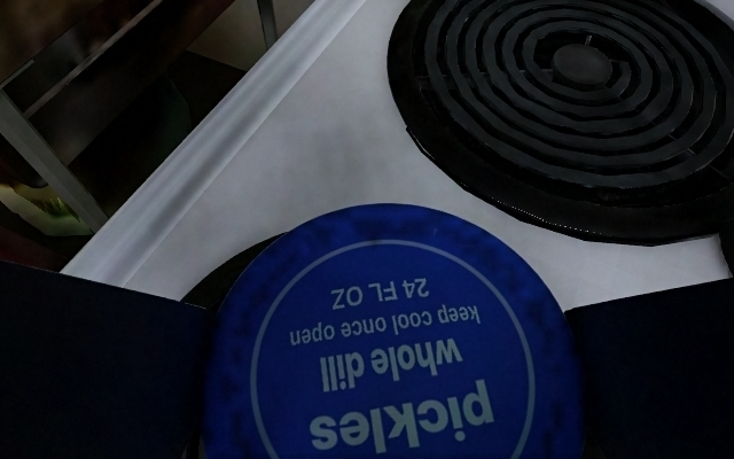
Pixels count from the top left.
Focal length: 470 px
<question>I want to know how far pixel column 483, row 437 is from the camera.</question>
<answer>7.6 centimetres</answer>
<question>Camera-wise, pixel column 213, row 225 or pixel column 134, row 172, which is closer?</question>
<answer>Pixel column 213, row 225</answer>
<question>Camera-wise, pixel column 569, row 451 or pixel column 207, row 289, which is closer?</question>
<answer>Pixel column 569, row 451</answer>
